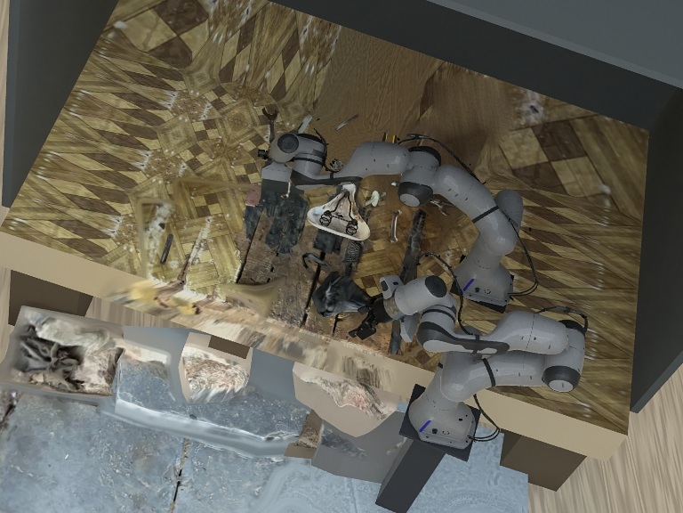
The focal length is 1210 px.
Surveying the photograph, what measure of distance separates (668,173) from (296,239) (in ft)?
4.792

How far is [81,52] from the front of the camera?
14.243ft

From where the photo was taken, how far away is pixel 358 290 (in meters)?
4.146

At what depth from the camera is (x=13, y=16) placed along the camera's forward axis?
11.030ft

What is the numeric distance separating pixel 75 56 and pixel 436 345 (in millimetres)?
1767

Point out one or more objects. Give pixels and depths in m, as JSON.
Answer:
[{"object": "dark grey seat cover", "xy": [329, 301], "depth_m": 4.108}, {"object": "dark grey mat", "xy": [293, 199], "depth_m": 4.346}, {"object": "black tyre tread strip", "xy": [353, 256], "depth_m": 4.256}, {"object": "white bicycle seat", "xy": [352, 217], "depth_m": 4.347}]

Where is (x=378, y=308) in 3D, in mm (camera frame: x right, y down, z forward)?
(106, 149, 3482)

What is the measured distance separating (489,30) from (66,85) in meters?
1.676

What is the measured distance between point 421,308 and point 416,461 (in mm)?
842

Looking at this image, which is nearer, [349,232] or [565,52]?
[349,232]

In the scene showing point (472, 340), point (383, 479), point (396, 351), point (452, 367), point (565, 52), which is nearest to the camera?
point (472, 340)

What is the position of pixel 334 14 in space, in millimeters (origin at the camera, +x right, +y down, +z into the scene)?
(-27, -979, 4922)

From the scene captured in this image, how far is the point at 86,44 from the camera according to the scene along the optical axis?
4.389 m

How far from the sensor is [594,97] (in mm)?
4964

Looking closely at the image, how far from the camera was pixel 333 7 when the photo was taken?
16.063ft

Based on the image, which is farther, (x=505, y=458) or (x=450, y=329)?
(x=505, y=458)

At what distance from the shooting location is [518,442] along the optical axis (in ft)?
14.474

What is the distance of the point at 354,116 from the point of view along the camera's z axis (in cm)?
465.2
